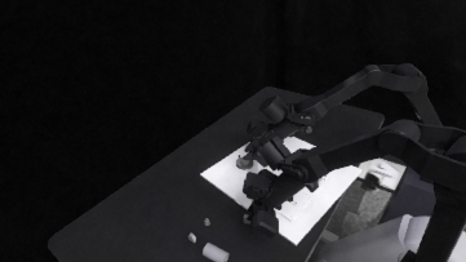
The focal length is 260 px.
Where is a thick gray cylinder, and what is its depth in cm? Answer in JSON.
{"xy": [220, 258], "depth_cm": 61.1}
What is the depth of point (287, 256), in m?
0.637
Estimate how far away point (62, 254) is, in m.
0.675
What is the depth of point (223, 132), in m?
1.091
